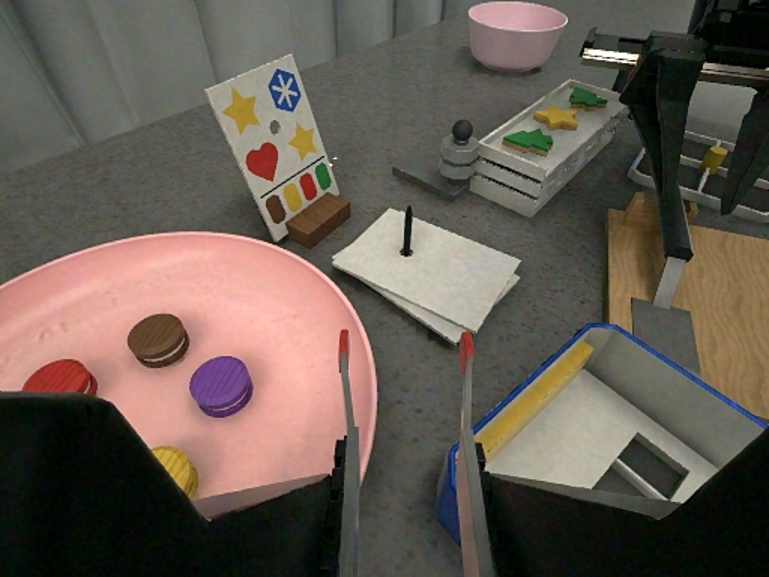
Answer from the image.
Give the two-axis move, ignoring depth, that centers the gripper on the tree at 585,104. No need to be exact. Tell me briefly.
0.17 metres to the right and 0.25 metres up should do it.
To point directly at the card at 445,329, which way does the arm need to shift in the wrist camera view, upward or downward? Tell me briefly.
Head up to aim at the card at 445,329.
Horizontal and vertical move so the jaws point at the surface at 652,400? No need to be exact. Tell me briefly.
Adjust 0.13 metres to the right and 0.01 metres up.
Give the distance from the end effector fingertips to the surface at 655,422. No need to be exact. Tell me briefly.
The fingertips are 0.17 metres from the surface at 655,422.
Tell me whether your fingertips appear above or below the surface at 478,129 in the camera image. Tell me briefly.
In the camera image, the fingertips are below the surface at 478,129.
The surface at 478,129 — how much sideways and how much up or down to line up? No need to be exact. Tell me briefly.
Correction is 0.09 metres to the right and 0.24 metres up.
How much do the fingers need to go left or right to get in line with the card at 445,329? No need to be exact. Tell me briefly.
Maybe 0.03 metres to the right.
